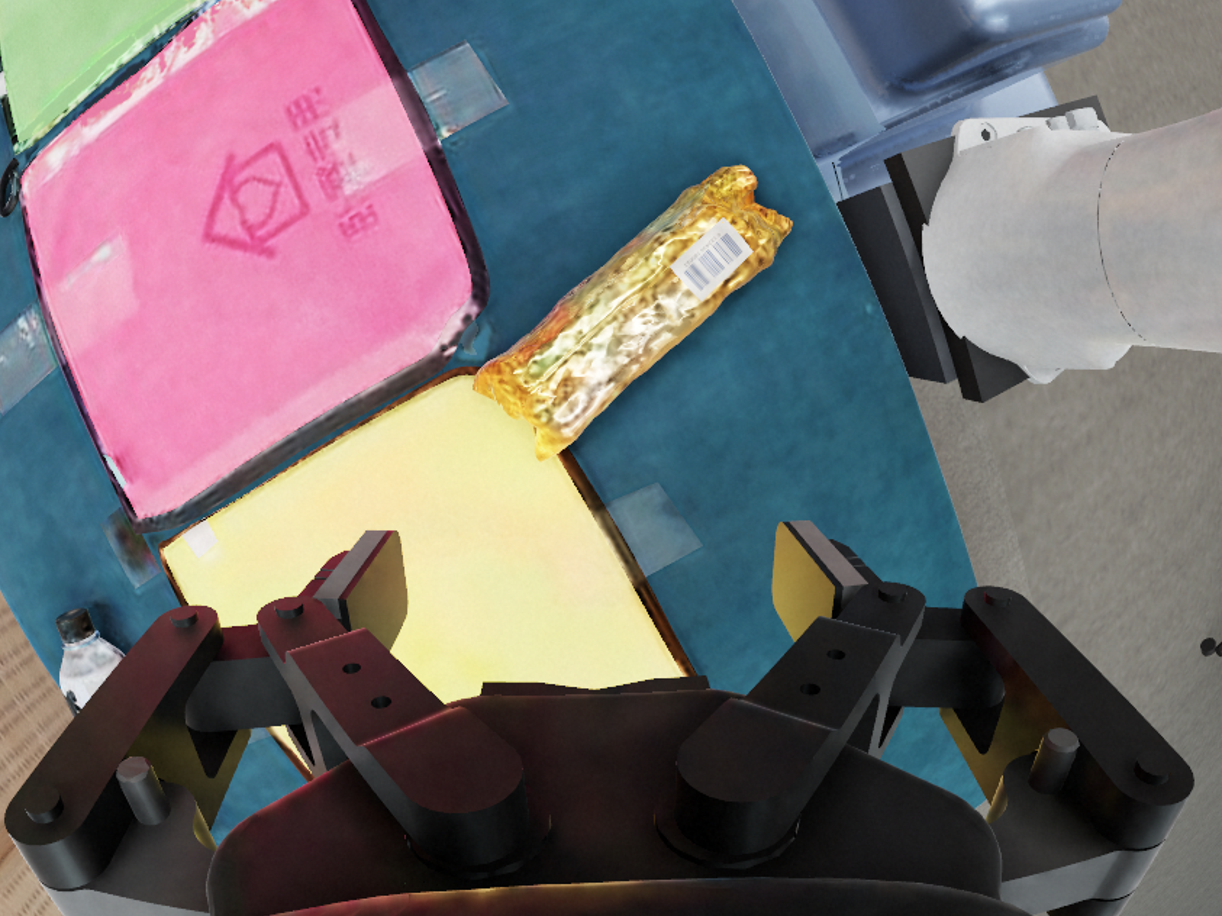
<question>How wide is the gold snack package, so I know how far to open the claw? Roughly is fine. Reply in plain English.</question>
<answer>It measures about 2 inches.</answer>
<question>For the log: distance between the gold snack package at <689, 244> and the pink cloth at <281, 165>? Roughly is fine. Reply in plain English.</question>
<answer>About 10 inches apart.</answer>
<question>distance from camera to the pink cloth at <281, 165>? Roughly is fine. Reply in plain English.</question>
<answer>I'd say 13 inches.</answer>
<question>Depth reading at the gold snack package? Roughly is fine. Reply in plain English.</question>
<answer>It's 13 inches away.</answer>
